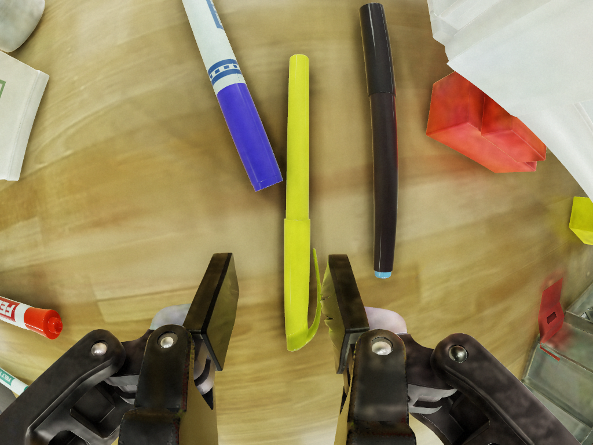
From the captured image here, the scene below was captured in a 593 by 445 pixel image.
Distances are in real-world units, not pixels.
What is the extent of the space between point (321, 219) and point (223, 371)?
9.7cm

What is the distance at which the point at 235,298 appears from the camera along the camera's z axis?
96 millimetres

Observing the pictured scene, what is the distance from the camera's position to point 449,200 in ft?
0.412

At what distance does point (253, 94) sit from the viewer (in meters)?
0.108

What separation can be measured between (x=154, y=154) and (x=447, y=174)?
0.490 ft

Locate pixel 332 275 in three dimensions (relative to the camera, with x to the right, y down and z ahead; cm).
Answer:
(1.1, 1.7, 8.0)

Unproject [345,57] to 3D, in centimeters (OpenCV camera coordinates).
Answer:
(2.4, -8.3, 11.0)

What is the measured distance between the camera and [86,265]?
0.349 ft

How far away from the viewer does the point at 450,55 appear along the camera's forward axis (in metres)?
0.062

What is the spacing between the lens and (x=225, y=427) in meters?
0.127

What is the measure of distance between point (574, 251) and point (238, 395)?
324mm

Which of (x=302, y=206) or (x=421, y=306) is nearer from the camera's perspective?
(x=302, y=206)

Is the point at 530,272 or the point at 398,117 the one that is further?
the point at 530,272

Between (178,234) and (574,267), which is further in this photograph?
(574,267)

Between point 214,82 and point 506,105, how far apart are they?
0.379ft

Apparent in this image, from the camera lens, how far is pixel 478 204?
0.129 meters

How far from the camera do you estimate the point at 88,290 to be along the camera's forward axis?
10.8cm
